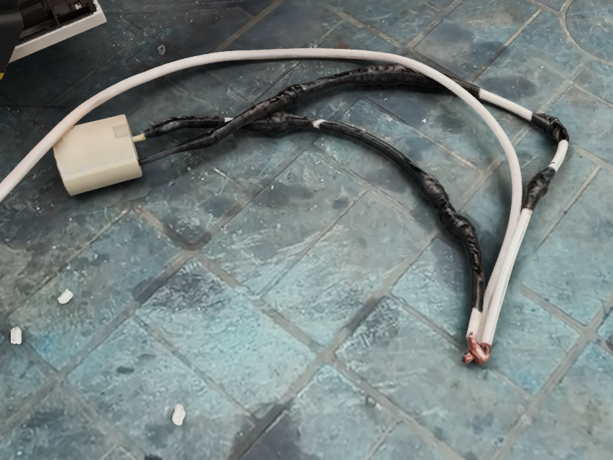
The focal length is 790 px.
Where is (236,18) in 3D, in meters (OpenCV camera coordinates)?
(-0.044, -0.133, 0.498)

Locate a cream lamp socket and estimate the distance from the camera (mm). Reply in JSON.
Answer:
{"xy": [96, 157], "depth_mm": 405}

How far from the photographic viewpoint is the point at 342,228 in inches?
16.28

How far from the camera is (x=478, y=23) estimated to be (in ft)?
1.61

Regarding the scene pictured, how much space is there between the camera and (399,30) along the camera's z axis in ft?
1.60

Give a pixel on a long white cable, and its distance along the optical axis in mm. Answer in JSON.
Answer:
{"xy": [516, 204], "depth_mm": 401}

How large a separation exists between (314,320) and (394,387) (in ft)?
0.17

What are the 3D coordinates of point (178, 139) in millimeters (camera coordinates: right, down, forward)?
(-72, -51, 448)

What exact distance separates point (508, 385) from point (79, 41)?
12.83 inches

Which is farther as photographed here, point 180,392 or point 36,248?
point 36,248

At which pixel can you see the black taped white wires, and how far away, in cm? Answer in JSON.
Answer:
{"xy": [273, 122], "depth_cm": 43.7}

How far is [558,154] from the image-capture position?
41.7 centimetres

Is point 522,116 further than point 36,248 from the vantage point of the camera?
Yes

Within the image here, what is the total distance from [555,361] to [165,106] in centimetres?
25.7

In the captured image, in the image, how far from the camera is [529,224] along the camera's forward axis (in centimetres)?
41.2

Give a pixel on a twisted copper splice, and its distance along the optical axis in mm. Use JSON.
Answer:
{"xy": [472, 349], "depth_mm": 366}

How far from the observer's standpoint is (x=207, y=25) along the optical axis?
1.626 ft

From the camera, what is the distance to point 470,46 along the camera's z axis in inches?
18.92

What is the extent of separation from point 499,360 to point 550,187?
4.22 inches

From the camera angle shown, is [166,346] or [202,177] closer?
[166,346]

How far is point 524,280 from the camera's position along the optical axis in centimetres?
39.5
